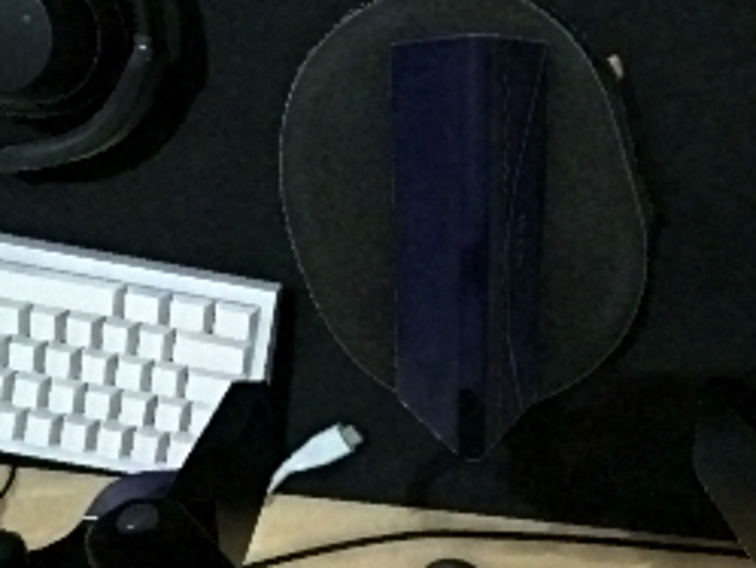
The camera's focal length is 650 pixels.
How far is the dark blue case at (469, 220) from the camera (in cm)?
24.7
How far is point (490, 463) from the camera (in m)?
0.39
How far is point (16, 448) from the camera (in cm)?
35.6
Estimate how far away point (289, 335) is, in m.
0.37
